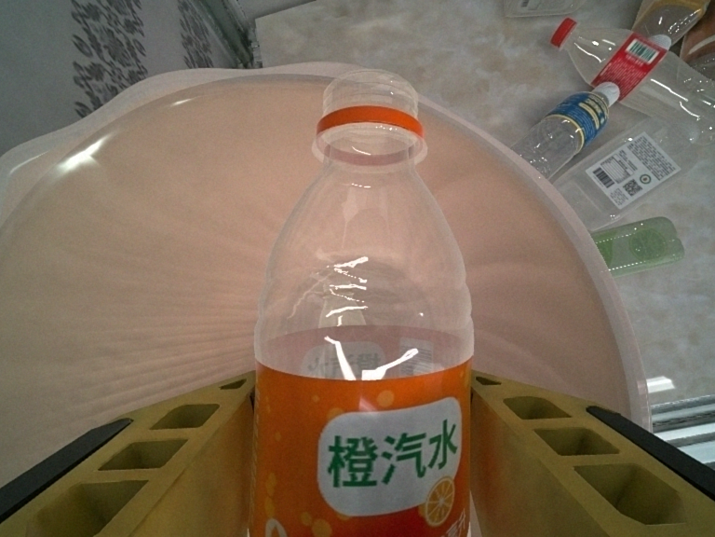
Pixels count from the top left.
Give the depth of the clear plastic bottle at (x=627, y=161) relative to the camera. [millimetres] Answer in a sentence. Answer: I'd say 327 millimetres.
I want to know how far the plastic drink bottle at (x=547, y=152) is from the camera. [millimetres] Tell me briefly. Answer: 331 millimetres from the camera.
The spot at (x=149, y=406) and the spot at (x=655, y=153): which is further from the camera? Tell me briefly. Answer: The spot at (x=655, y=153).
